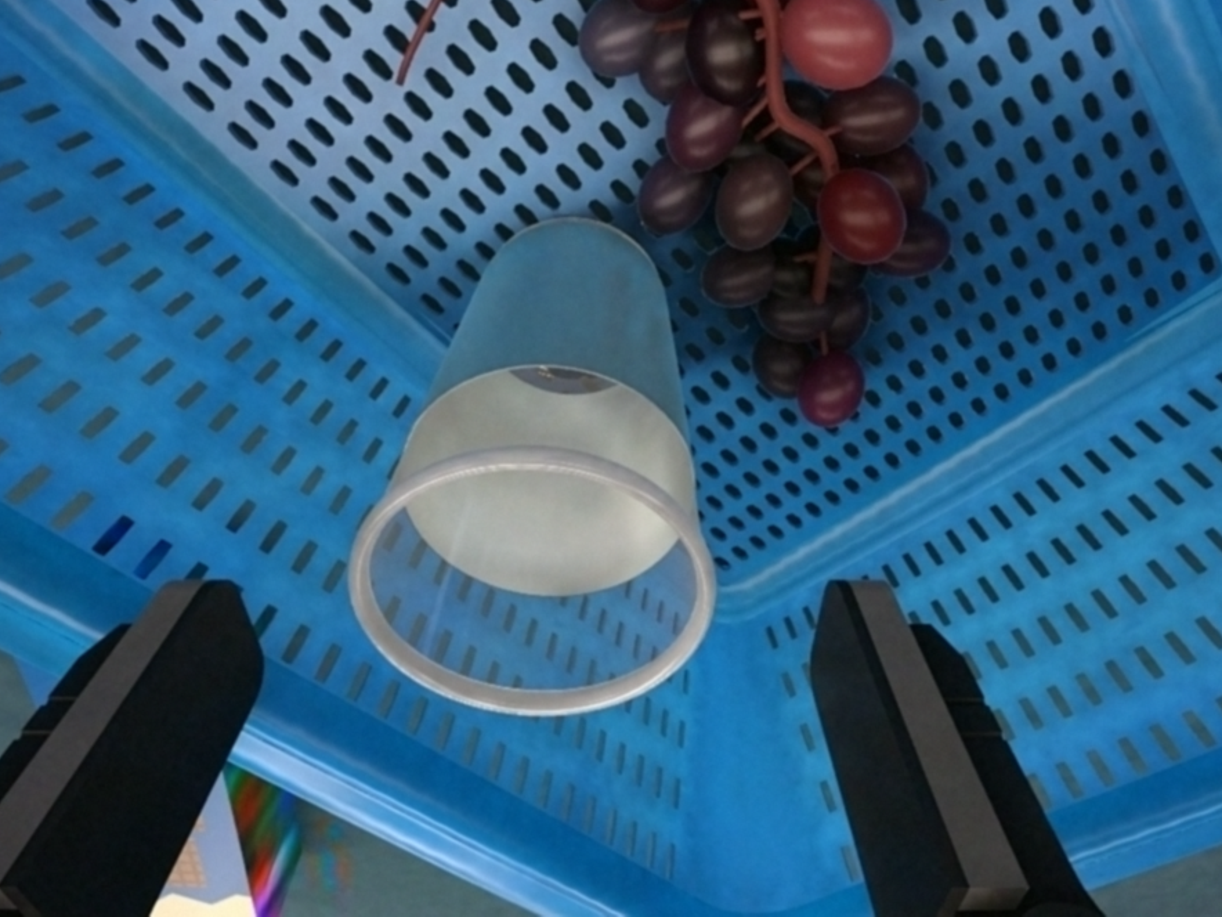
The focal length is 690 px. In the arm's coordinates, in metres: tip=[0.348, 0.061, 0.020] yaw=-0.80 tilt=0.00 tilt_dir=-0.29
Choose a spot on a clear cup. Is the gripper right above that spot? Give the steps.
Clear cup: at (521, 516)
Spot straight below the gripper: (570, 306)
Offset right in the picture ≈ -0.008 m
Offset up in the picture ≈ -0.023 m
Picture right, in the arm's axes = (cos(yaw), sin(yaw)) = (cos(-0.80), sin(-0.80)) = (0.697, -0.717)
Picture up, in the arm's axes = (-sin(yaw), cos(yaw)) = (0.717, 0.697)
Move = offset right × picture right + offset up × picture up = -0.008 × (0.697, -0.717) + (-0.023) × (0.717, 0.697) = (-0.022, -0.010) m
Goal = tip + move = (0.348, 0.061) + (-0.022, -0.010) = (0.326, 0.051) m
Length of the move = √((-0.022)² + (-0.010)²) = 0.024 m
Lined up (within 0.02 m)? 0.024 ≥ 0.02, so no
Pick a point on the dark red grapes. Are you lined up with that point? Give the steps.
Dark red grapes: at (649, 13)
Spot straight below the gripper: (570, 306)
Offset right in the picture ≈ 0.019 m
Offset up in the picture ≈ 0.071 m
Picture right, in the arm's axes = (cos(yaw), sin(yaw)) = (cos(-0.80), sin(-0.80)) = (0.697, -0.717)
Picture up, in the arm's axes = (-sin(yaw), cos(yaw)) = (0.717, 0.697)
Move = offset right × picture right + offset up × picture up = 0.019 × (0.697, -0.717) + 0.071 × (0.717, 0.697) = (0.064, 0.036) m
Goal = tip + move = (0.348, 0.061) + (0.064, 0.036) = (0.412, 0.097) m
Length of the move = √(0.064² + 0.036²) = 0.073 m
Lined up (within 0.02 m)? 0.073 ≥ 0.02, so no
